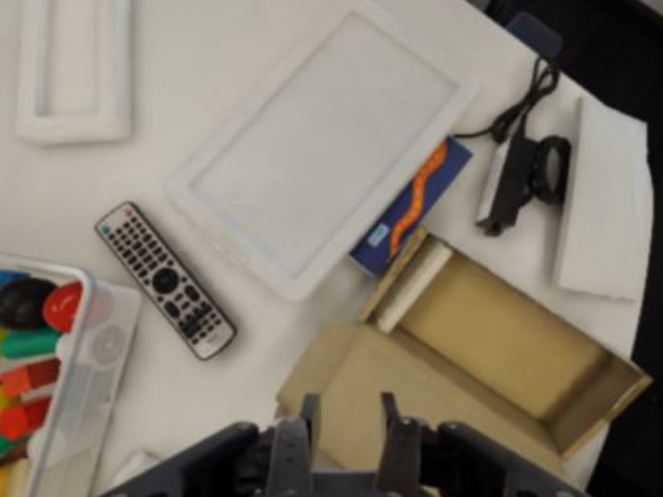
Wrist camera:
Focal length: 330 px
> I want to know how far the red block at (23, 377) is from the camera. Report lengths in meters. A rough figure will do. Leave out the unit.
0.36
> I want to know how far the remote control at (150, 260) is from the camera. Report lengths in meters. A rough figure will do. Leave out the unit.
0.39
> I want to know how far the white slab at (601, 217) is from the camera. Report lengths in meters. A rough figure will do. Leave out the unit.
0.36
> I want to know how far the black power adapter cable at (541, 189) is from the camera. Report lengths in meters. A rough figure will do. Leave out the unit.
0.36
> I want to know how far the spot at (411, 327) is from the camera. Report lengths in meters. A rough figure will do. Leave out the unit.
0.38
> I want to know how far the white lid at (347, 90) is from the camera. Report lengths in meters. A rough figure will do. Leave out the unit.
0.37
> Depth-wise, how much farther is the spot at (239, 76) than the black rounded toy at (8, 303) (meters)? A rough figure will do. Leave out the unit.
0.08
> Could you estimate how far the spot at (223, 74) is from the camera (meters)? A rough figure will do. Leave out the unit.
0.44
